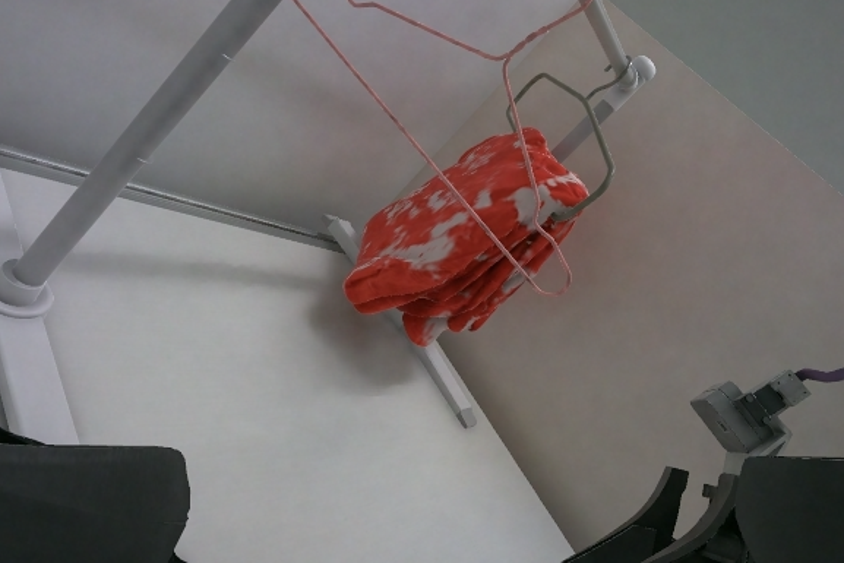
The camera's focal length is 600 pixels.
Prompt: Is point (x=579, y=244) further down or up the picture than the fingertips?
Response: Point (x=579, y=244) is further up in the picture.

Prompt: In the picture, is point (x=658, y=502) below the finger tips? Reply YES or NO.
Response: YES.

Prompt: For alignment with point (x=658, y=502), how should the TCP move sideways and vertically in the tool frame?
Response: 0.150 m to the right and 0.269 m down.

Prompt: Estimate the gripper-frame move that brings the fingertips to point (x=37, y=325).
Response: The fingertips will meet point (x=37, y=325) after a gripper-frame move of 0.288 m to the left, 0.154 m down and 0.289 m forward.

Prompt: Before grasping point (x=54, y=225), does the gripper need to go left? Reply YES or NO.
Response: YES.

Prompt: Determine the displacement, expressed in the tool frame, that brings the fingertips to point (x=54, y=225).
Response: You'd move 0.262 m to the left, 0.083 m down and 0.299 m forward.

